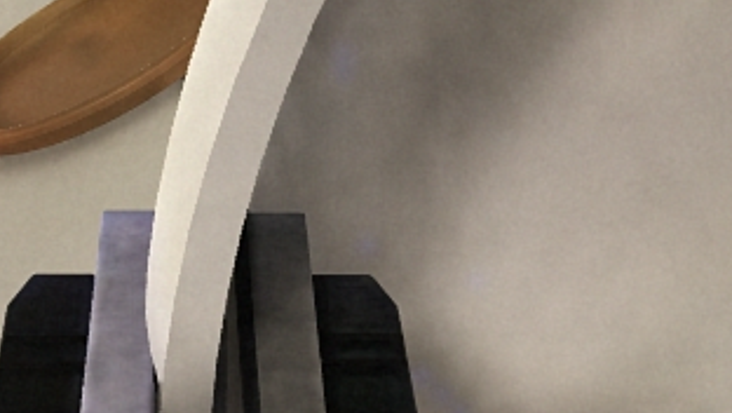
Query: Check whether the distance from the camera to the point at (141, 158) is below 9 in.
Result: Nope.
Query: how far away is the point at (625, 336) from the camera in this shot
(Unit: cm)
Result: Roughly 20.8 cm from the viewpoint.
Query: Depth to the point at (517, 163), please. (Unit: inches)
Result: Roughly 7.4 in from the viewpoint.
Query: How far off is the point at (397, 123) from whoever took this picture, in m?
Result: 0.180 m from the camera.
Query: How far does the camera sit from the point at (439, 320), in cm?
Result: About 19.3 cm.
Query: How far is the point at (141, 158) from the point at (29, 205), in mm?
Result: ~33 mm
